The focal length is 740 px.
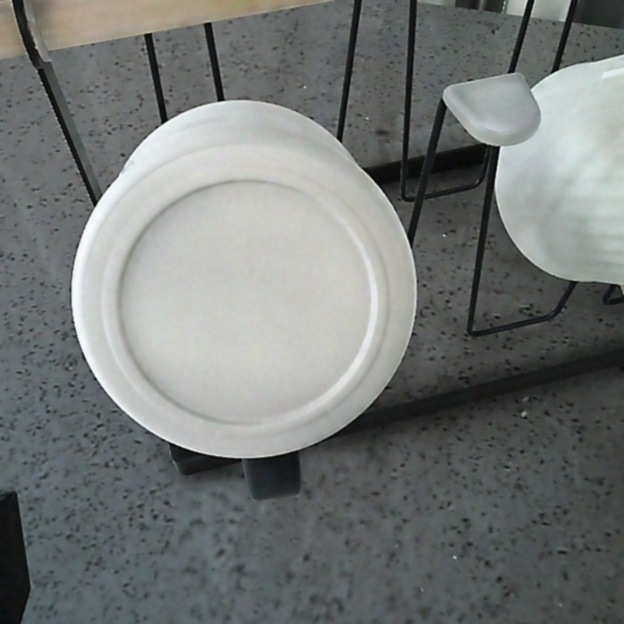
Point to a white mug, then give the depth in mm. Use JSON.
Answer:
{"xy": [307, 308], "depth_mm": 186}

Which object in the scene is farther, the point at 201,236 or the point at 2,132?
the point at 2,132

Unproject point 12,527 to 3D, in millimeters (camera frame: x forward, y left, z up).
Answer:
(115, 47, -34)

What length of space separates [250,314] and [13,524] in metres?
0.083

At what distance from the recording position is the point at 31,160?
398 mm

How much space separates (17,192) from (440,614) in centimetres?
28.9

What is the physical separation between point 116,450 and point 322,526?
0.092 m

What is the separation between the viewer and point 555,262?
0.881 feet

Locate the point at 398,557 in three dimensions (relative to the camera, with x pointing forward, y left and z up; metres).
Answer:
(0.288, -0.033, -0.095)

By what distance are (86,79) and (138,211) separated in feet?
0.967

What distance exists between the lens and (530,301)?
0.348 m

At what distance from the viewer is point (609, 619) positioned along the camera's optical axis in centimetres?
27.5

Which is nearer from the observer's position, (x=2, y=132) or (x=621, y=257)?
(x=621, y=257)

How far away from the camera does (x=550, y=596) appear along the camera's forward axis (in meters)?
0.280

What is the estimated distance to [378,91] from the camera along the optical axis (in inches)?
16.67

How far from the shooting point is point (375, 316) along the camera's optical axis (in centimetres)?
18.7

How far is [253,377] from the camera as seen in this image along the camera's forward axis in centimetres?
19.0

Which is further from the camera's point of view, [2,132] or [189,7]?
[2,132]
